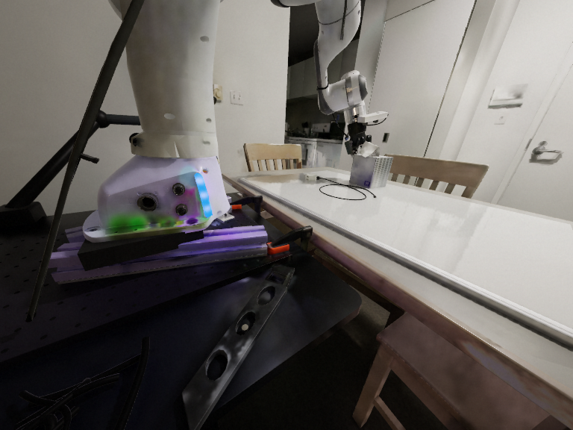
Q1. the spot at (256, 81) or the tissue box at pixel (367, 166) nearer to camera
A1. the tissue box at pixel (367, 166)

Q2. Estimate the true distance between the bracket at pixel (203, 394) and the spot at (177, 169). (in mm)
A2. roughly 271 millimeters

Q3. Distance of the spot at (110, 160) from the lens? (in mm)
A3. roughly 1302 millimeters

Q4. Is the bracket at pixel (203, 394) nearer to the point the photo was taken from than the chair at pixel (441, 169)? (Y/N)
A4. Y

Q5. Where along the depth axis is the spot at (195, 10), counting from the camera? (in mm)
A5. roughly 214 millimeters

